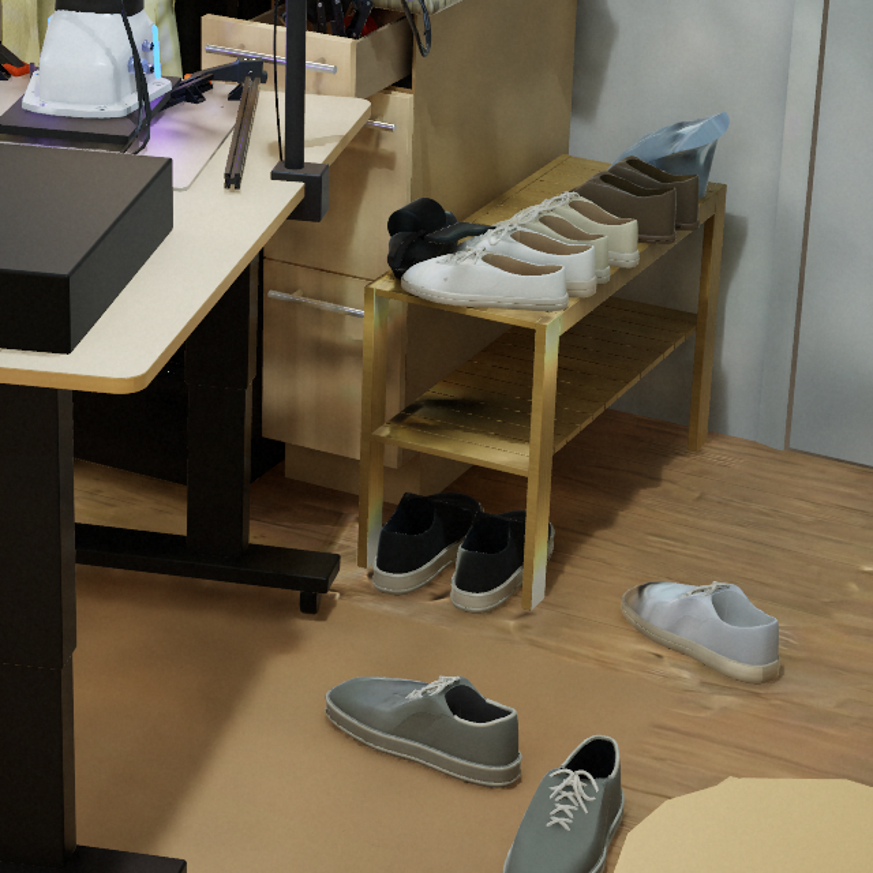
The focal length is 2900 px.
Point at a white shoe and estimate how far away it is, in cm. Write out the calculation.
Position in the image: (491, 278)
Opposite edges: (406, 272), (565, 282)
Span in pixels = √((565 - 406)² + (282 - 272)²) = 159 px
Actual span ≈ 22.7 cm
Depth = focal length · actual span / span in pixels = 2900 · 22.7 / 159 = 414.0 cm
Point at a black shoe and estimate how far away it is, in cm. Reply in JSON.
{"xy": [491, 543], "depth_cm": 423.5}
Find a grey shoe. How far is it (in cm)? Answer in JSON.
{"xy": [564, 832], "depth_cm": 350.9}
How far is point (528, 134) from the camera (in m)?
4.543
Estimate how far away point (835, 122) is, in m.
4.472
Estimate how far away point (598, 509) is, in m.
4.488
